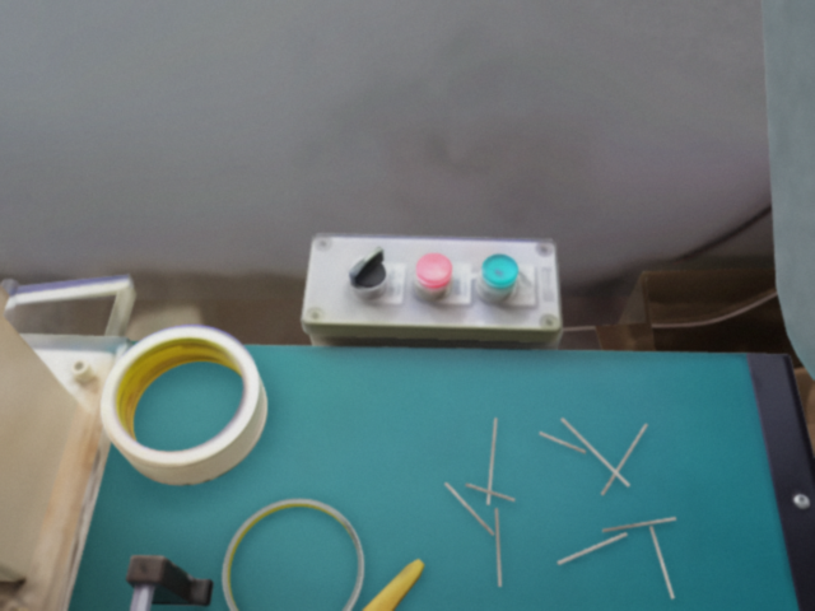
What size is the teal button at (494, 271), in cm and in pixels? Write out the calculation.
Actual span ≈ 2.4 cm
Opposite edges: (481, 271), (518, 271)
Span in pixels = 518 − 481 = 37 px
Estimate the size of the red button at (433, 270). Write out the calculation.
Actual span ≈ 2.3 cm
Opposite edges: (416, 270), (452, 270)
Span in pixels = 452 − 416 = 36 px
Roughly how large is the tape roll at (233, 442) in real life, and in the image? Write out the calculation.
Actual span ≈ 9.5 cm
Opposite edges: (112, 442), (257, 369)
Span in pixels = √((257 − 112)² + (442 − 369)²) = 162 px
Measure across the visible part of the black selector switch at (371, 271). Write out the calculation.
Actual span ≈ 2.2 cm
Opposite edges: (362, 259), (381, 283)
Span in pixels = √((381 − 362)² + (283 − 259)²) = 31 px
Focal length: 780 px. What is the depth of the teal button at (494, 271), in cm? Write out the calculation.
Depth = focal length × actual span ÷ span in pixels = 780 × 2.4 ÷ 37 = 50.6 cm
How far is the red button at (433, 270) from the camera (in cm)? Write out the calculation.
Depth = focal length × actual span ÷ span in pixels = 780 × 2.3 ÷ 36 = 49.8 cm
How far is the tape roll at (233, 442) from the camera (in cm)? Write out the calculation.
Depth = focal length × actual span ÷ span in pixels = 780 × 9.5 ÷ 162 = 45.7 cm
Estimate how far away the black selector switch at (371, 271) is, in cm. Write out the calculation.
Depth = focal length × actual span ÷ span in pixels = 780 × 2.2 ÷ 31 = 55.4 cm
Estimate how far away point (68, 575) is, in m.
0.445
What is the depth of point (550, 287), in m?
0.537
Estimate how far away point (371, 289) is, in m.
0.525
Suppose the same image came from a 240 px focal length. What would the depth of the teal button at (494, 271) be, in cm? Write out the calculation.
Depth = focal length × actual span ÷ span in pixels = 240 × 2.4 ÷ 37 = 15.6 cm
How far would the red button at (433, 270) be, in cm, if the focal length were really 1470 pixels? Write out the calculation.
Depth = focal length × actual span ÷ span in pixels = 1470 × 2.3 ÷ 36 = 93.9 cm
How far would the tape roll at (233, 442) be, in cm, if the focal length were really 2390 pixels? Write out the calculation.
Depth = focal length × actual span ÷ span in pixels = 2390 × 9.5 ÷ 162 = 140.2 cm
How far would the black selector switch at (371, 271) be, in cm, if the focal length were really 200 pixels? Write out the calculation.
Depth = focal length × actual span ÷ span in pixels = 200 × 2.2 ÷ 31 = 14.2 cm
